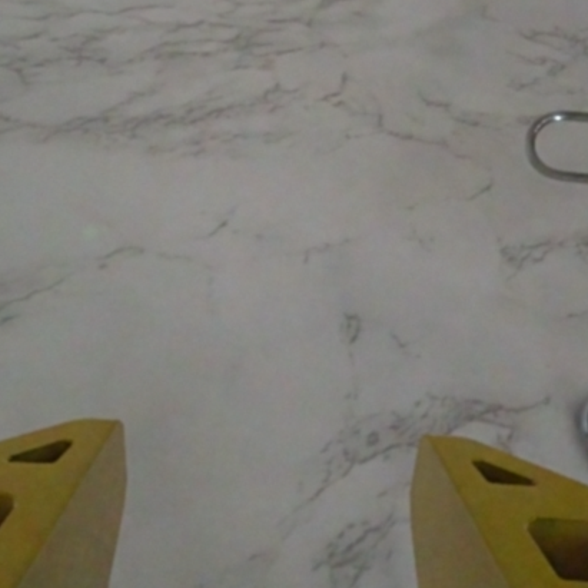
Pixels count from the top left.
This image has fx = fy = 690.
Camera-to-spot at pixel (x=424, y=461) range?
9.0 cm.
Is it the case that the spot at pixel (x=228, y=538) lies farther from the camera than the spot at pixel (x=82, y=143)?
No.
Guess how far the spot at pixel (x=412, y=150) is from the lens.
33.7 cm.
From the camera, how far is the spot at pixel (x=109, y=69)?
34.2 cm.
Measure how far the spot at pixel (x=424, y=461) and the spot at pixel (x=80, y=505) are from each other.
4.1 cm.
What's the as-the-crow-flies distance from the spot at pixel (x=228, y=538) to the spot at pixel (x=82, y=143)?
18.4 cm.
